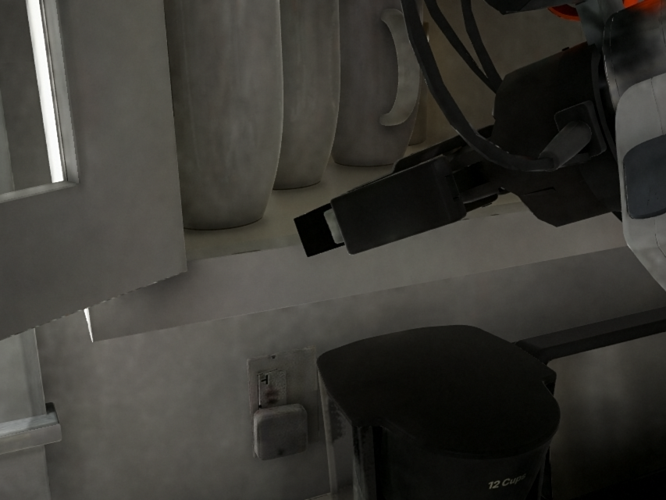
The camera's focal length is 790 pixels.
Depth-wise, the plug-in adapter at (291, 433) or point (461, 405): which comes first? Reply in plain English. -> Between the plug-in adapter at (291, 433) and point (461, 405), the lens is nearest to point (461, 405).
In terms of depth, which comes first from the camera: point (597, 112) or point (386, 357)? Reply in plain English. -> Of point (386, 357) and point (597, 112), the one nearer the lens is point (597, 112).
What's the length of the vector from point (198, 191) to the plug-in adapter at (291, 433) (centimeters)? Reply in plain English. -> The distance of point (198, 191) from the plug-in adapter at (291, 433) is about 43.9 centimetres.
the depth at point (471, 457) (centimeters)? Reply in plain English. -> The z-distance from the camera to point (471, 457) is 60.2 centimetres.
Depth reading at point (154, 333) (centimeters)? Reply in plain English. -> The camera's distance to point (154, 333) comes out to 78.9 centimetres.
point (198, 191) further from lens than point (600, 462)
Return a boolean. -> false
